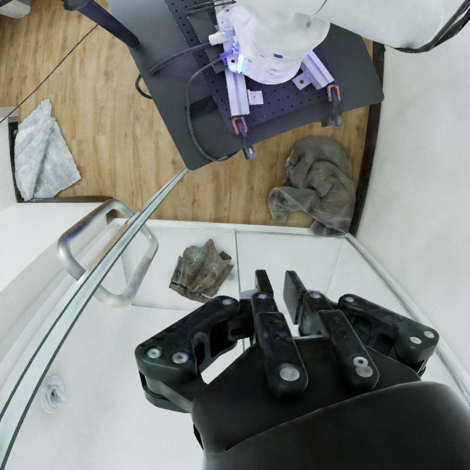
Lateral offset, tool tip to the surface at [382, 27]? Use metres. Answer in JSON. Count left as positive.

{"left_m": -0.103}

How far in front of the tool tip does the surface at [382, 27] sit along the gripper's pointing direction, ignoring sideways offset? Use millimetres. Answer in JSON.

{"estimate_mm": 14}

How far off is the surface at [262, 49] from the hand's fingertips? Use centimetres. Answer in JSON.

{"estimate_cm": 34.4}

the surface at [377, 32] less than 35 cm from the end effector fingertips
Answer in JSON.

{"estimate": true}

